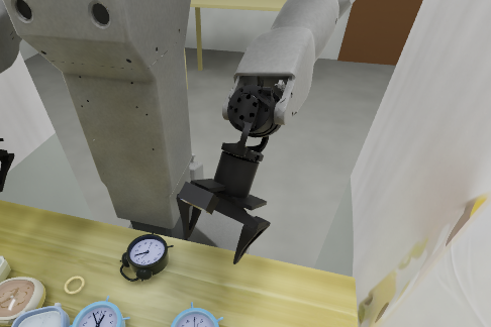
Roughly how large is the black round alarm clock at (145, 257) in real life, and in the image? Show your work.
Real span: about 11.0 cm
Opposite edges: (129, 280), (161, 237)
Span in pixels = sqrt((161 - 129)^2 + (280 - 237)^2) = 54 px
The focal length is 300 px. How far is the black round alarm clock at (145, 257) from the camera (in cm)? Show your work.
Distance = focal length * real span / span in pixels = 300 * 11.0 / 54 = 61.1 cm
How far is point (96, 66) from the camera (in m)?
0.48
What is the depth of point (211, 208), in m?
0.37
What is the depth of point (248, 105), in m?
0.38
